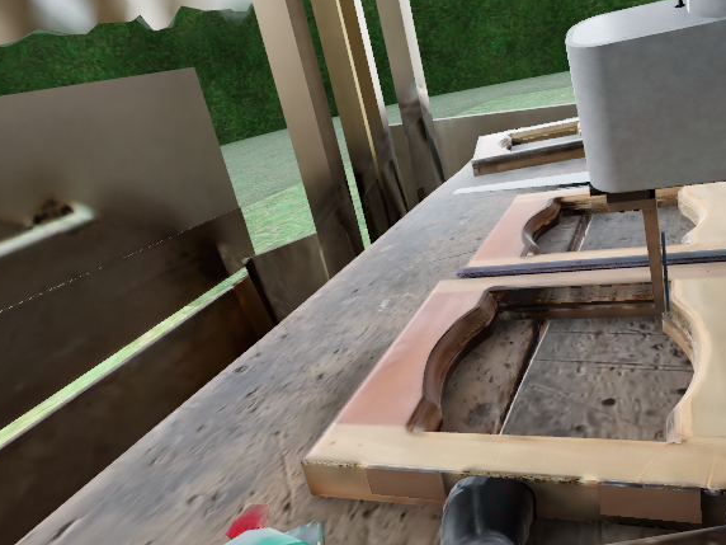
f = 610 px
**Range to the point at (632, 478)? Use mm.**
303 millimetres

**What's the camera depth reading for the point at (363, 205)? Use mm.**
2248 millimetres

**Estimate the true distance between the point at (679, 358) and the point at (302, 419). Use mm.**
296 millimetres

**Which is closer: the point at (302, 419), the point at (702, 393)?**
the point at (702, 393)

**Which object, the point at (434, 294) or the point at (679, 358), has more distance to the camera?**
the point at (434, 294)

